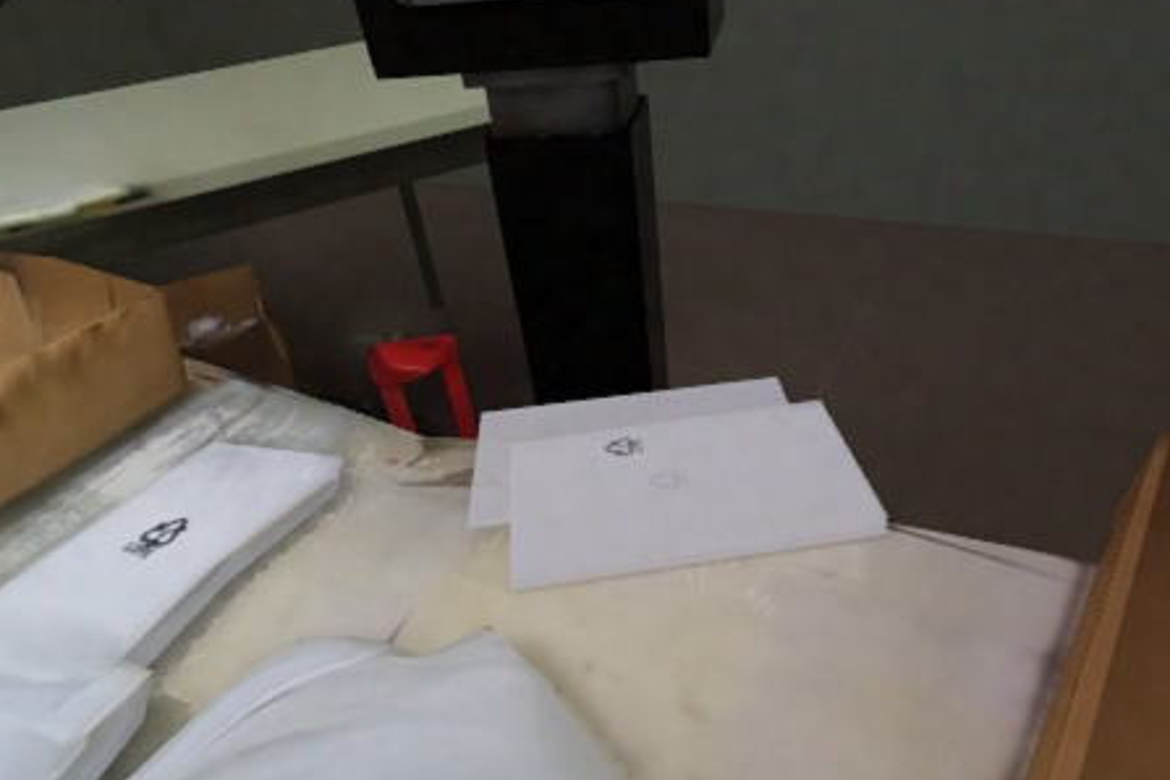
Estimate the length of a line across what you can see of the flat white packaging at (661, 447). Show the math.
Actual size ≈ 18.6 cm
Endpoints: (474, 470), (800, 431)
Size in the image = sqrt((800 - 474)^2 + (470 - 431)^2) = 328 px
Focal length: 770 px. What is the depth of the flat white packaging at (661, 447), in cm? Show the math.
Depth = focal length * actual size / size in the image = 770 * 18.6 / 328 = 43.7 cm
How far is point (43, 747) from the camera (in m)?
0.291
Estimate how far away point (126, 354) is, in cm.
50.7
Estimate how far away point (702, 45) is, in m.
0.613
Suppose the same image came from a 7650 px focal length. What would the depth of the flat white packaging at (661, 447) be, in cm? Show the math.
Depth = focal length * actual size / size in the image = 7650 * 18.6 / 328 = 433.8 cm
